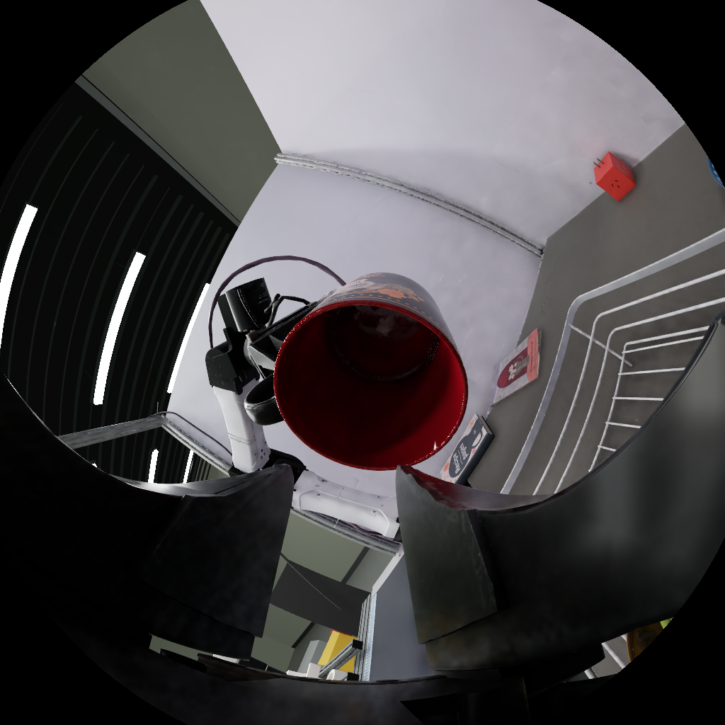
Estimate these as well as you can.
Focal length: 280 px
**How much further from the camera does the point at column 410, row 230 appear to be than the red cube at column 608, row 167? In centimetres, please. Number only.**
49.5

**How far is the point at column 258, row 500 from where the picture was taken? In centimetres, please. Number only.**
7.0

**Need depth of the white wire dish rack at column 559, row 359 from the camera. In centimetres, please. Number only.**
25.6

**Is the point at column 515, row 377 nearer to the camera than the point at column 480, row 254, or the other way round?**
point at column 515, row 377

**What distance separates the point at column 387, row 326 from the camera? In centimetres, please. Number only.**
23.1

